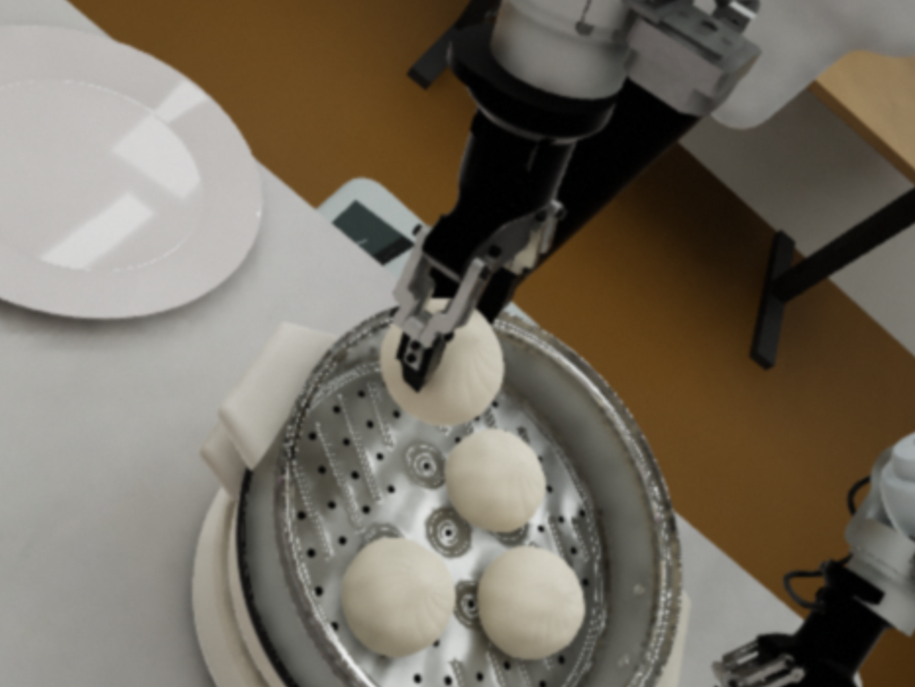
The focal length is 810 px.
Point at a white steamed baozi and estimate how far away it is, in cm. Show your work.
Pixel: (411, 601)
Edges: (347, 568), (445, 626)
Apparent size = √((445 - 347)² + (626 - 568)²) = 114 px
Real size ≈ 7.0 cm
Depth = focal length · real size / apparent size = 810 · 7.0 / 114 = 49.7 cm
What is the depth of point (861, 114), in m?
1.818
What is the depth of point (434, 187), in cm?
207.9
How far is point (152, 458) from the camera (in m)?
0.641
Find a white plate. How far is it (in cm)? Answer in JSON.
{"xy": [95, 146], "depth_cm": 74.6}
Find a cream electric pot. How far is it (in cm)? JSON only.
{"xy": [230, 597], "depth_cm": 53.6}
